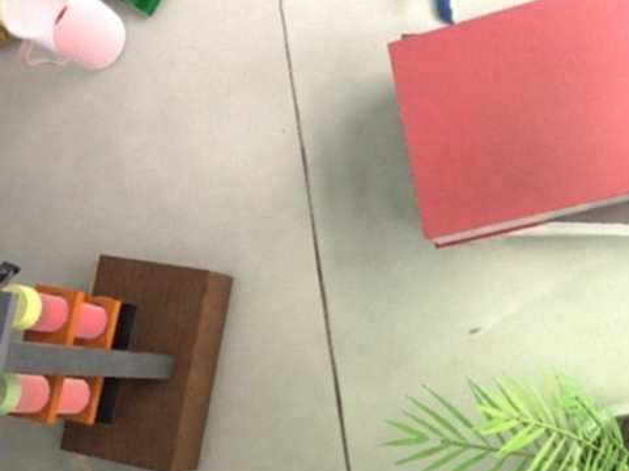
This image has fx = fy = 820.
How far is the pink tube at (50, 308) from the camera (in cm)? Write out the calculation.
Physical size ≈ 2.8 cm
Opposite edges: (45, 332), (54, 295)
Size in the image = √((54 − 45)² + (332 − 295)²) = 38 px
Depth = focal length × physical size ÷ size in the image = 820 × 2.8 ÷ 38 = 60.4 cm
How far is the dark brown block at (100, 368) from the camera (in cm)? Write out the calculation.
Physical size ≈ 17.9 cm
Opposite edges: (84, 455), (122, 257)
Size in the image = √((122 − 84)² + (455 − 257)²) = 202 px
Depth = focal length × physical size ÷ size in the image = 820 × 17.9 ÷ 202 = 72.7 cm
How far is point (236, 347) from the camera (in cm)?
76.3
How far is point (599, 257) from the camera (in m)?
0.687
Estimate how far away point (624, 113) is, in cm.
59.6
